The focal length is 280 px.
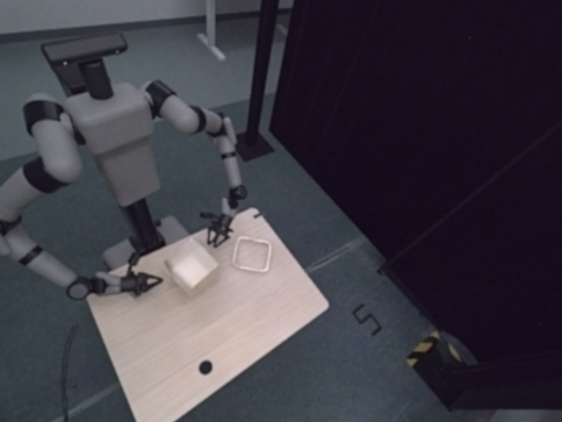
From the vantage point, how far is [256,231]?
131.8 centimetres

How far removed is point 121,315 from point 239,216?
0.646m

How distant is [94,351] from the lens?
4.551 feet

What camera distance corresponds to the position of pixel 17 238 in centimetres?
74.5

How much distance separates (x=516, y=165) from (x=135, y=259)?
1534mm

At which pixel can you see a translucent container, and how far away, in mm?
(179, 256), 1002 mm

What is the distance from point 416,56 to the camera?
149.1 centimetres

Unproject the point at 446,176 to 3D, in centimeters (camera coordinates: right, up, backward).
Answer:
(90.0, 17.8, -157.4)

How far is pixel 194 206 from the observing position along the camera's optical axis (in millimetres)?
2068

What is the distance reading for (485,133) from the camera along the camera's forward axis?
1363 mm

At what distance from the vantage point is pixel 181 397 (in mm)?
869

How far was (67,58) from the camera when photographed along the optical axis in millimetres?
627

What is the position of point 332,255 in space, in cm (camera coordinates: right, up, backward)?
(37.9, -34.2, -205.8)

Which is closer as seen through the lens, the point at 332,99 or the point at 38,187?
the point at 38,187

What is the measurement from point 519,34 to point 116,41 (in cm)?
142.4

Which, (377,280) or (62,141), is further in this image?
(377,280)

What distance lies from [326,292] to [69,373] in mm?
1525
